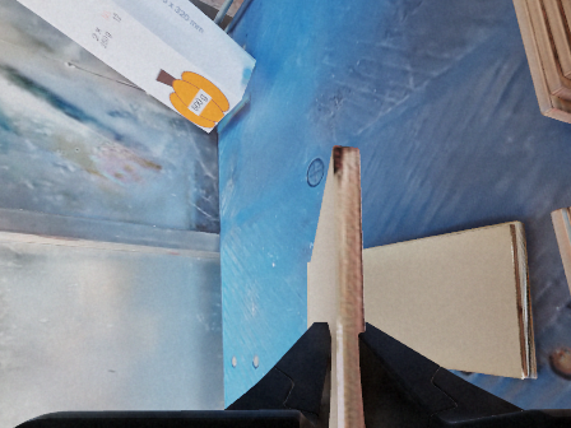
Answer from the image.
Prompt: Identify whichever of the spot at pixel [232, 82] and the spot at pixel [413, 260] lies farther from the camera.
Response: spot at pixel [232, 82]

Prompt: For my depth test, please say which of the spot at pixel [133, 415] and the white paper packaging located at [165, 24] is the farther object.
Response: white paper packaging located at [165, 24]

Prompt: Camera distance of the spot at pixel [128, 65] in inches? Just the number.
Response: 25.7

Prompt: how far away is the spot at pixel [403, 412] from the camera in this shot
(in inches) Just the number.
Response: 2.4

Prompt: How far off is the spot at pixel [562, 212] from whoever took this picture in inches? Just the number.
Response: 7.9

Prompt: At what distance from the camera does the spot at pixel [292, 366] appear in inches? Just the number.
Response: 2.7

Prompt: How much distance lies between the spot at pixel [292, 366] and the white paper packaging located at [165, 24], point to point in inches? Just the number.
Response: 25.7

